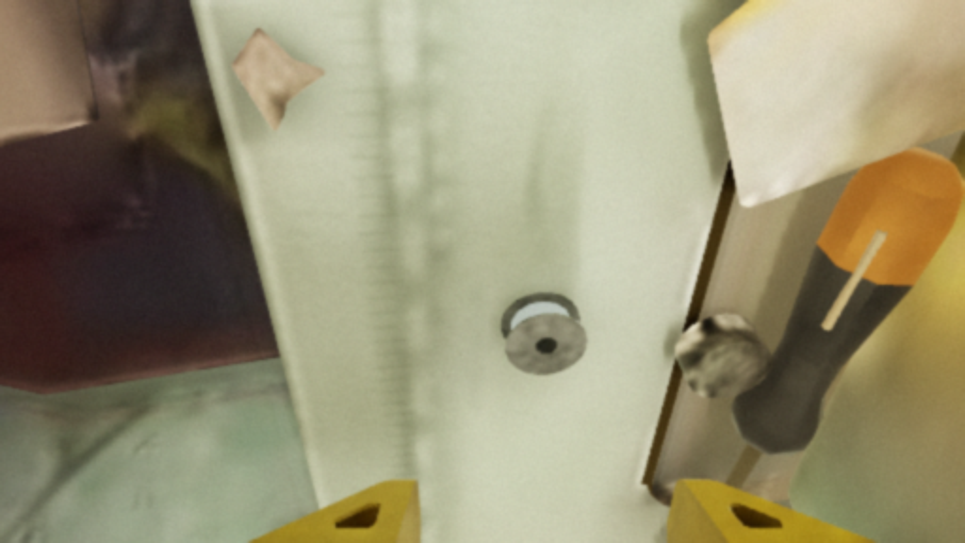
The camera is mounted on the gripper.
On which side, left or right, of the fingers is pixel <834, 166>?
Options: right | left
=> right
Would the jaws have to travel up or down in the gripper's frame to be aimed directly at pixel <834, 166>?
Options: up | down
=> up
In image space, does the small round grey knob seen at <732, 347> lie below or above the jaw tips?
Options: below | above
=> above
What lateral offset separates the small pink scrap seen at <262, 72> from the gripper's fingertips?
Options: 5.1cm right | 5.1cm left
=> 5.1cm left
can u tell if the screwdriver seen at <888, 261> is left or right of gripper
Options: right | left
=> right
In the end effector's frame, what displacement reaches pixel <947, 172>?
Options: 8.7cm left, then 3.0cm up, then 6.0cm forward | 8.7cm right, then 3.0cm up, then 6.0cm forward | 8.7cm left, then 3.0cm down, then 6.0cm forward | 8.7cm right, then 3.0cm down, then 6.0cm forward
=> 8.7cm right, then 3.0cm up, then 6.0cm forward
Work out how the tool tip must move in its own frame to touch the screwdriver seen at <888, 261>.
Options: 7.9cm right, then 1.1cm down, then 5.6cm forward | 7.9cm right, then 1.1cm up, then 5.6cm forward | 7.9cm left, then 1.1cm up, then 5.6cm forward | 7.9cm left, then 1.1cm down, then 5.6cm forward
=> 7.9cm right, then 1.1cm up, then 5.6cm forward
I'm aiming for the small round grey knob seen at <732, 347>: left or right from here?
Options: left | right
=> right
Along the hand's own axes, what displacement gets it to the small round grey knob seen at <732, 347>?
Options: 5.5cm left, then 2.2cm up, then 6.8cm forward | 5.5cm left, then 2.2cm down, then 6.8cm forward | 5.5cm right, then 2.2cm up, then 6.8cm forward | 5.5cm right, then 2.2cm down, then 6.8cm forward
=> 5.5cm right, then 2.2cm down, then 6.8cm forward
